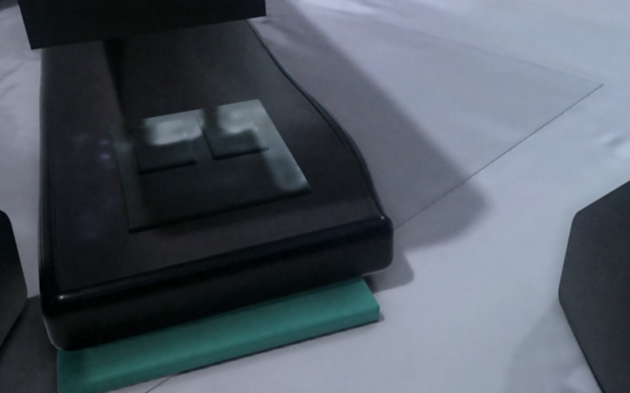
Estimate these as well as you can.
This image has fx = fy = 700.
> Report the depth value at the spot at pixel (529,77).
12.9 centimeters
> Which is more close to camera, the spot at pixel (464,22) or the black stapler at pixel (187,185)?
the black stapler at pixel (187,185)
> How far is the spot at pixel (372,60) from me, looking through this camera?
13.7 centimeters
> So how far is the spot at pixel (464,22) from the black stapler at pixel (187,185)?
9.1 centimeters
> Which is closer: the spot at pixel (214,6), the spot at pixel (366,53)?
the spot at pixel (214,6)
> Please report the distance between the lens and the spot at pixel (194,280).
7.4 centimeters
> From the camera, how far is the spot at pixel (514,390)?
7.1 centimeters
